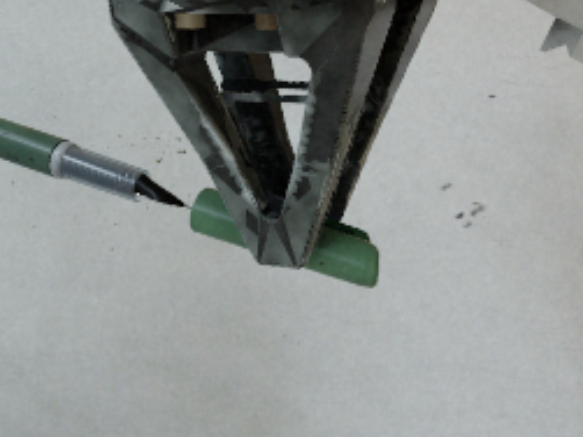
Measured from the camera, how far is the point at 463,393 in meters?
0.378

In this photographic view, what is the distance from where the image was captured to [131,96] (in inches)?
20.39

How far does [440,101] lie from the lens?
19.67 inches

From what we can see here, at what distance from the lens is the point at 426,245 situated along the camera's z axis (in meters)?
0.432

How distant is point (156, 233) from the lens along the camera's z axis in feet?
1.471

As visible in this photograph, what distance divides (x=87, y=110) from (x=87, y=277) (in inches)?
4.92

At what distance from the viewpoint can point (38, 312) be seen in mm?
421

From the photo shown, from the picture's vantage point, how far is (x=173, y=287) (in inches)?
16.76

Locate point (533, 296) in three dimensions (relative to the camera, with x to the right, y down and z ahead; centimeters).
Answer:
(11.9, 3.8, 40.8)

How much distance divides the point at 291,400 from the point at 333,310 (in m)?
0.052

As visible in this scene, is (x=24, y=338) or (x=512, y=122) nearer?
(x=24, y=338)

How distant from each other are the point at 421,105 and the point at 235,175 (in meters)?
0.299

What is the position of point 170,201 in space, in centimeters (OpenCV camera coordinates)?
(-3.5, -0.5, 24.5)

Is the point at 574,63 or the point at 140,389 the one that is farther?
the point at 574,63

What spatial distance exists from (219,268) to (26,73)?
0.669ft

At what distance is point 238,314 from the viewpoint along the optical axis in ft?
1.354

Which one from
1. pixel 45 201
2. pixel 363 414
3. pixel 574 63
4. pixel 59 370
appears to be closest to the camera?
pixel 363 414

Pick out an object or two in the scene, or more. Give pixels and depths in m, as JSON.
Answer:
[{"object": "green pen cap", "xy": [349, 252], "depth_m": 0.223}]
